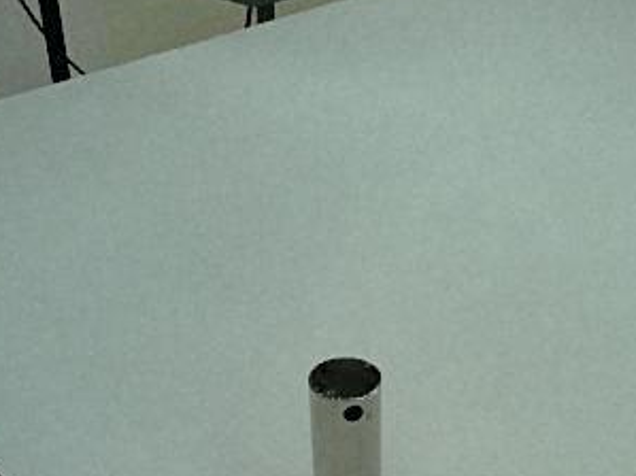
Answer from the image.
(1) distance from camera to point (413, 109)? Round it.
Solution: 62 cm
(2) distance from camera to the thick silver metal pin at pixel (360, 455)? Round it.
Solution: 26 cm
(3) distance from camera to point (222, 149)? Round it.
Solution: 57 cm
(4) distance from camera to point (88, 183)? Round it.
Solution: 53 cm
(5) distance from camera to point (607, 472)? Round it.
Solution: 31 cm
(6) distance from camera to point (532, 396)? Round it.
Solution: 35 cm
